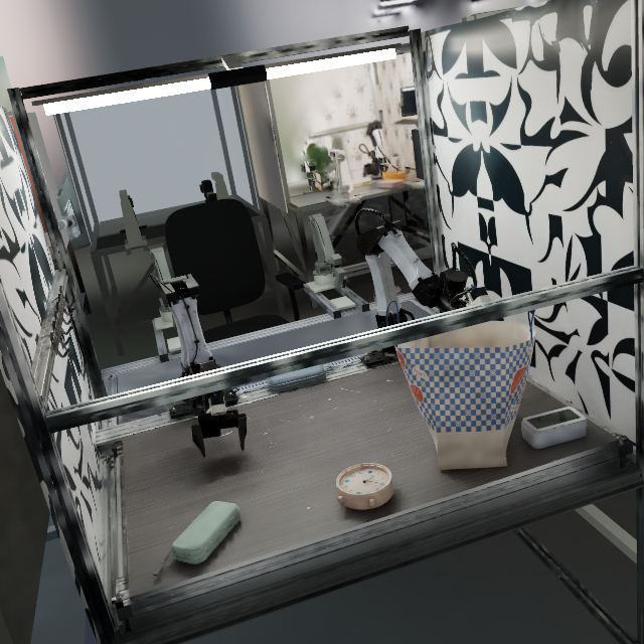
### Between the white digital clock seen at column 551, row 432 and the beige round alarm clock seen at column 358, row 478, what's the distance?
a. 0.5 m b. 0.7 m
a

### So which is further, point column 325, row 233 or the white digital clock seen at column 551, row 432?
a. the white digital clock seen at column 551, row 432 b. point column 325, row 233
b

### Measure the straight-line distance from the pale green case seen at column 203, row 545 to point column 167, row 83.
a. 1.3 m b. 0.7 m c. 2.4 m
a

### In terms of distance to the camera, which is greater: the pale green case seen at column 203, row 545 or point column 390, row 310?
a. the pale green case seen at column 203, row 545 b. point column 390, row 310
b

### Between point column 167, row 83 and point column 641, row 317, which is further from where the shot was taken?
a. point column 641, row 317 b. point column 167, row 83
b

